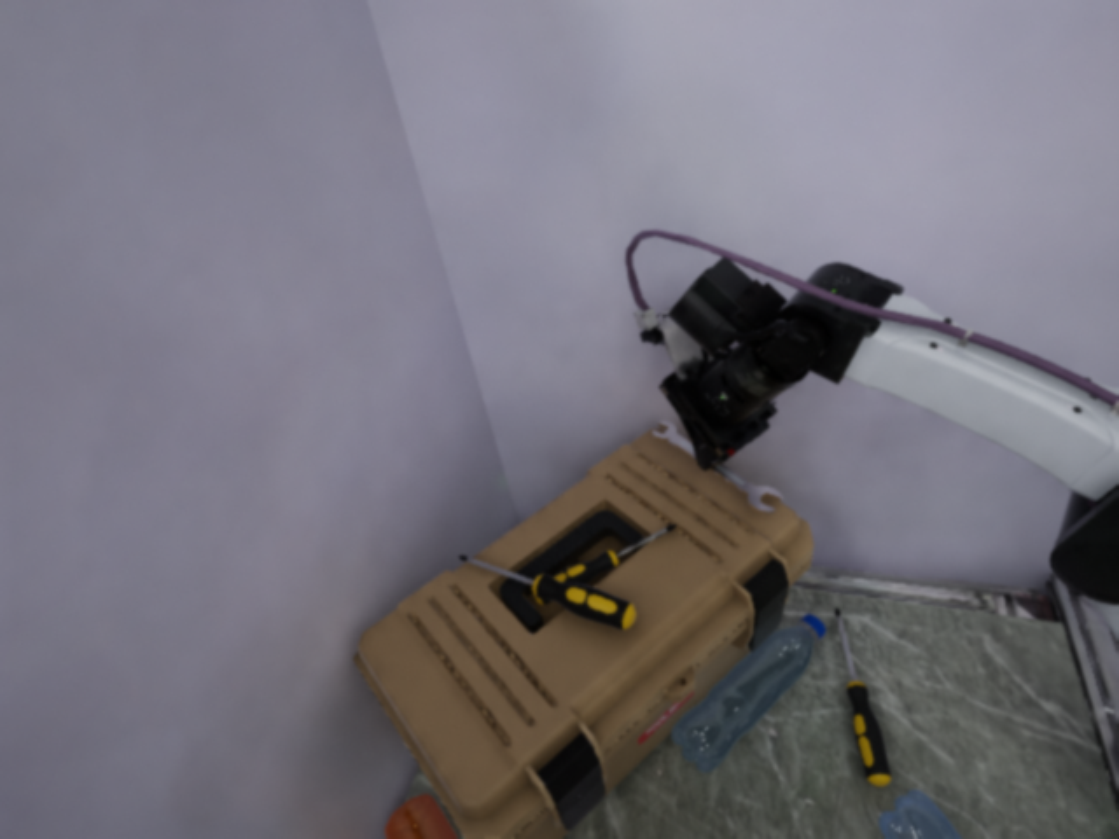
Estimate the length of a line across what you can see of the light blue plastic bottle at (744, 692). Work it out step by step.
True size ~ 21.5 cm
Edges: (684, 758), (809, 622)
Apparent size = sqrt((809 - 684)**2 + (758 - 622)**2) = 185 px
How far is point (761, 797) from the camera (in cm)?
70.0
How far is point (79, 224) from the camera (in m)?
0.386
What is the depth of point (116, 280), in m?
0.409
